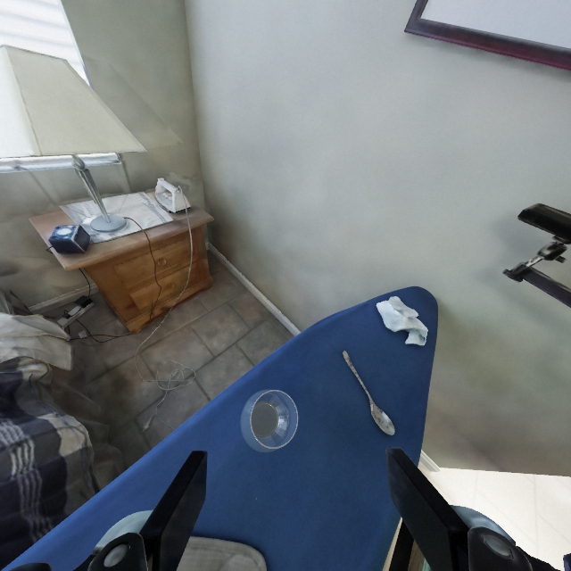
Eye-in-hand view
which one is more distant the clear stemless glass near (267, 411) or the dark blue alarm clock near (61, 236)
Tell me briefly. The dark blue alarm clock is the farther one.
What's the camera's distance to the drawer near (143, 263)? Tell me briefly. I'd say 1014 millimetres.
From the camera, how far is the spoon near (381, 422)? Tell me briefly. It's about 404 millimetres away.
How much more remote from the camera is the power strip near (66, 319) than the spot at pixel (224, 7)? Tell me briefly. The power strip near (66, 319) is 449 millimetres farther back.
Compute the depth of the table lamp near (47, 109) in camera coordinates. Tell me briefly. Roughly 526 millimetres from the viewpoint.
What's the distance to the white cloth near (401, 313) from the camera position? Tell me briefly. I'd estimate 529 millimetres.
